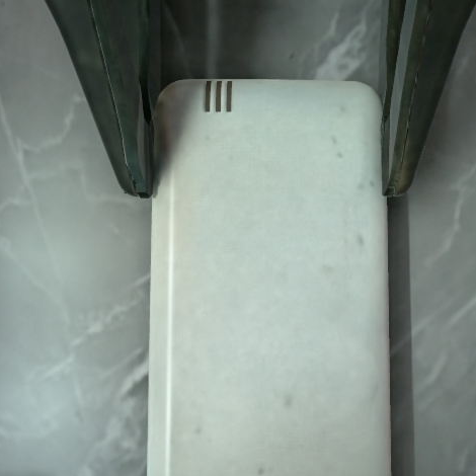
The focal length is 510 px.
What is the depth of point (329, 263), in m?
0.109
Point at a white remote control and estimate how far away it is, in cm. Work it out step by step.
Location: (225, 366)
Edges: (150, 331), (388, 331)
Size in the image = 388 - 150 = 238 px
Actual size: about 5.1 cm
Depth = focal length * actual size / size in the image = 510 * 5.1 / 238 = 10.9 cm
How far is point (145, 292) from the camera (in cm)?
12.6
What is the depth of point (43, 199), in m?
0.128
